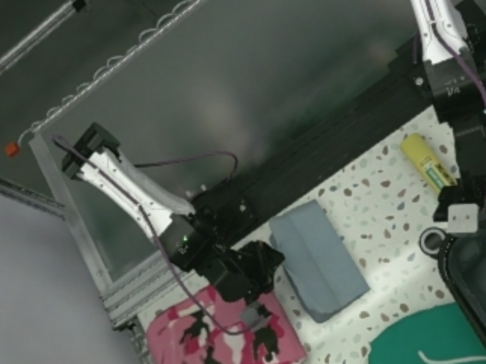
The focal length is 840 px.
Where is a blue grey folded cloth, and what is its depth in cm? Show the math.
Position in the image: (322, 268)
Edges: (285, 213), (343, 309)
Span in the image = √((343 - 285)² + (309 - 213)²) = 112 px
Actual span ≈ 22.4 cm
Depth = focal length × actual span / span in the image = 840 × 22.4 / 112 = 168.0 cm
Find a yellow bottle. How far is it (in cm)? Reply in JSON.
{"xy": [439, 172], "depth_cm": 157.3}
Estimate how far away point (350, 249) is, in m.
1.638
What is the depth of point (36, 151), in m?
2.002
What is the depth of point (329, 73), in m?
1.745
